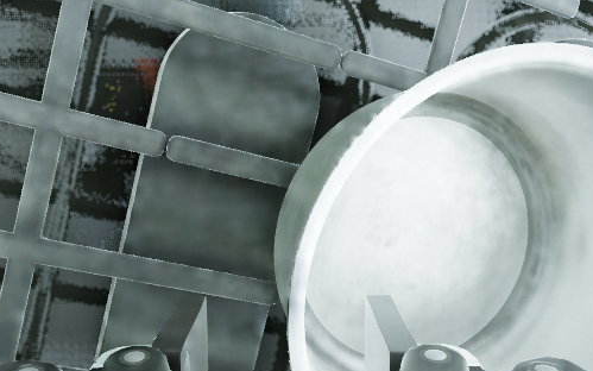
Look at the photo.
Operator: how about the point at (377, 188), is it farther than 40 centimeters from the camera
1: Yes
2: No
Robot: 2
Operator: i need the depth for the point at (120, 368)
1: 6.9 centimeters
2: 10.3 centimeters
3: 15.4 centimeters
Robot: 2
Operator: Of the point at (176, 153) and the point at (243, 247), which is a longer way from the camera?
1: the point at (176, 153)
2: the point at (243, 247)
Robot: 2
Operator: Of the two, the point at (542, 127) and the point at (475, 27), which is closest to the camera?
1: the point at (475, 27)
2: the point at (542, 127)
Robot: 2
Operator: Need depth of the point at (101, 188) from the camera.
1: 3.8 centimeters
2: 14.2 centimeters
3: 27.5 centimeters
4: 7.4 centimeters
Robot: 3
